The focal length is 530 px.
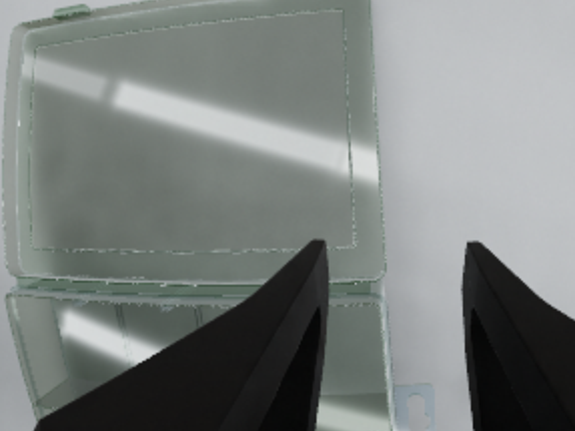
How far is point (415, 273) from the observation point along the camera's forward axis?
9.82 inches

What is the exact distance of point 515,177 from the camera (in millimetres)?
231

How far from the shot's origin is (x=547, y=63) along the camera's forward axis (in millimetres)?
218

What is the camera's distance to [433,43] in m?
0.227

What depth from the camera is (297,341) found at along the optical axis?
8.6 cm

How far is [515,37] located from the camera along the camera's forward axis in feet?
0.716

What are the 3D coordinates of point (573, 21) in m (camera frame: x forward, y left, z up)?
(0.211, -0.133, 0.090)

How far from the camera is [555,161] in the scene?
226 mm

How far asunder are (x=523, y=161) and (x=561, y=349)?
190 mm

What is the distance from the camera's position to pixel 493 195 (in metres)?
0.235

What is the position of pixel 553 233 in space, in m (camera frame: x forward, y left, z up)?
(0.232, -0.126, -0.012)

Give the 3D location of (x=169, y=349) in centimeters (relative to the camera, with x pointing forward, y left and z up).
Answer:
(6.7, 1.6, -1.8)

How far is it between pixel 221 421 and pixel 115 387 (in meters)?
0.014

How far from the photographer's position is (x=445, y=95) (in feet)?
0.756
